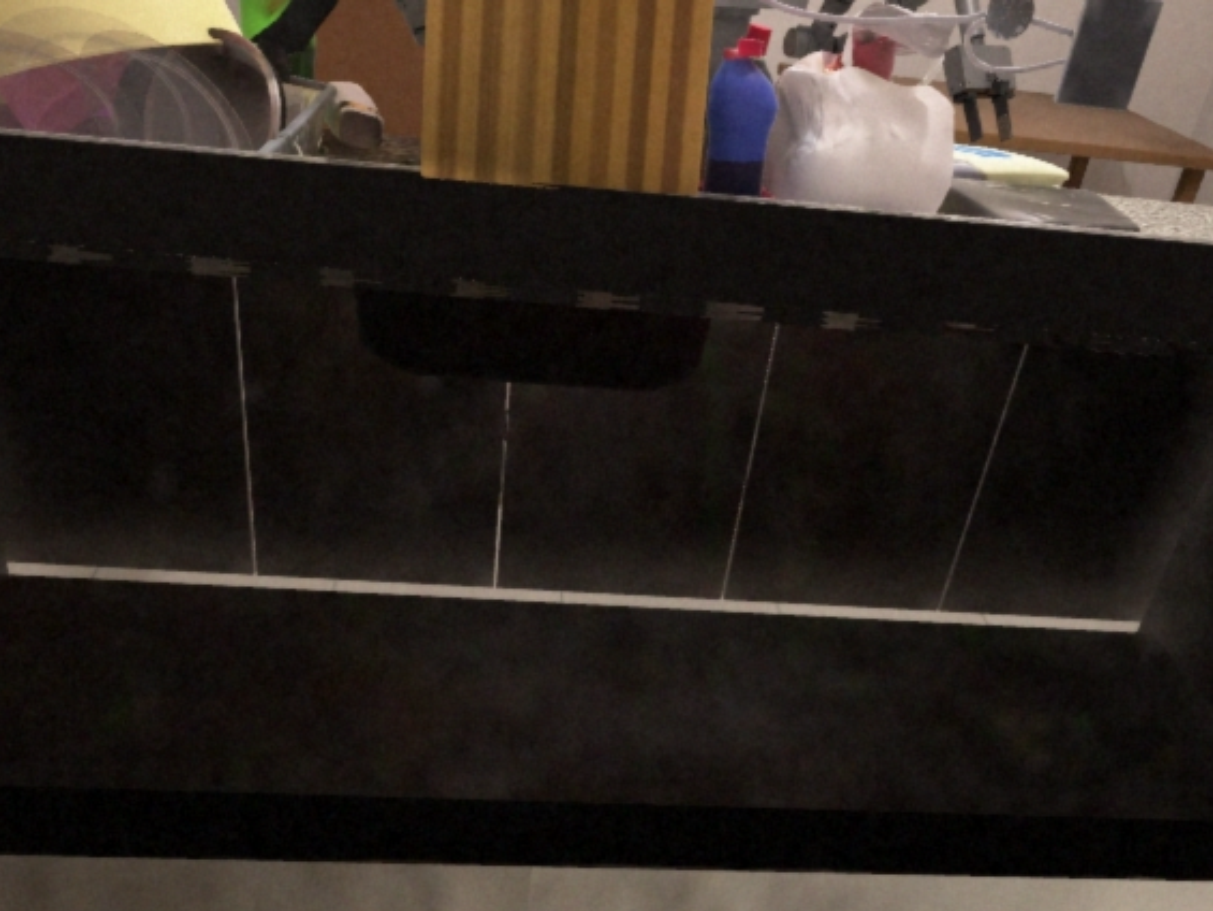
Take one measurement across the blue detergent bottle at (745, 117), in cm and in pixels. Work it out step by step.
Physical size ≈ 7.1 cm
Opposite edges: (706, 114), (774, 120)
Size in the image = √((774 - 706)² + (120 - 114)²) = 68 px
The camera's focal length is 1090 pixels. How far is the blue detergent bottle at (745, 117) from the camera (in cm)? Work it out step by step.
Depth = focal length · physical size / size in the image = 1090 · 7.1 / 68 = 113.8 cm
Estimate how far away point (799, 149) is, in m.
1.172
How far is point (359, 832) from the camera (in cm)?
157.0
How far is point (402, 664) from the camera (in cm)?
177.8
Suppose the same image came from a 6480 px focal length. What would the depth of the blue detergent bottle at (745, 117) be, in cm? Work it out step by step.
Depth = focal length · physical size / size in the image = 6480 · 7.1 / 68 = 676.6 cm
